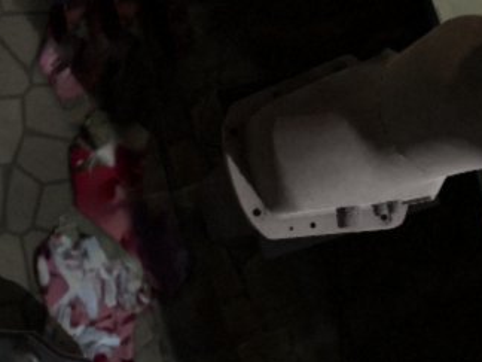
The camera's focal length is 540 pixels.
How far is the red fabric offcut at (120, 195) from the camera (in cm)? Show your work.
Actual span ≈ 46.0 cm
Endpoints: (97, 110), (145, 281)
Apparent span = sqrt((145 - 97)^2 + (281 - 110)^2) = 178 px
Depth = focal length * actual span / apparent span = 540 * 46.0 / 178 = 139.6 cm
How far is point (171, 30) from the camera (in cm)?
138.2
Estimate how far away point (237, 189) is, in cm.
50.6
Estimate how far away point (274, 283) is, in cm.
143.6
